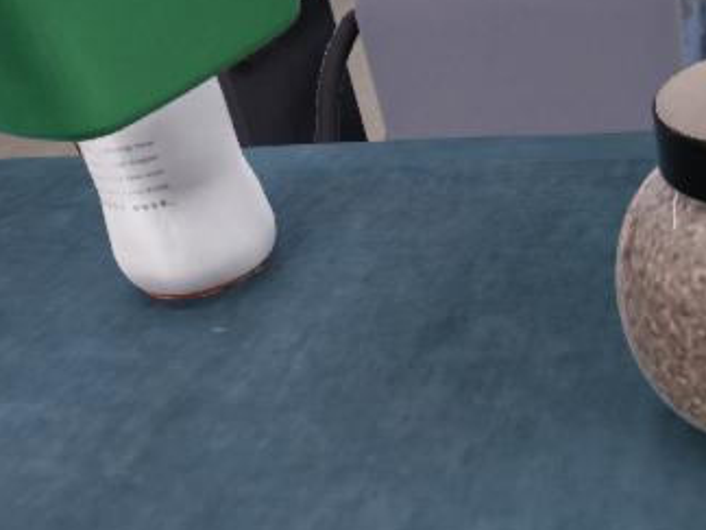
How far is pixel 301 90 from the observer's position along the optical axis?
2.637ft

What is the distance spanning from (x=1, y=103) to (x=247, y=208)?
0.196 meters

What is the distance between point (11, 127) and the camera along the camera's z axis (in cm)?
28.1

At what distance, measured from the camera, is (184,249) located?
459 millimetres

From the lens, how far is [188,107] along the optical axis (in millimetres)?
442

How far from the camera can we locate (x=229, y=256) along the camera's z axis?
0.465 meters

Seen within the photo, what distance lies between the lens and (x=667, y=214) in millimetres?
295

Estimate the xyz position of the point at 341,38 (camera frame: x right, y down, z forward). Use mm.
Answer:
(-6, -147, 755)

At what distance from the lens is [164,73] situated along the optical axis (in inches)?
10.75

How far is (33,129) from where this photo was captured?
274mm

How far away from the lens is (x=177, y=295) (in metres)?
0.476

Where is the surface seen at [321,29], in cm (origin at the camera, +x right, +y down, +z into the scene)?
(-2.1, -16.6, 82.5)

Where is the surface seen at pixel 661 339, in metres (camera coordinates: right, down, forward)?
(0.083, 0.020, 0.299)
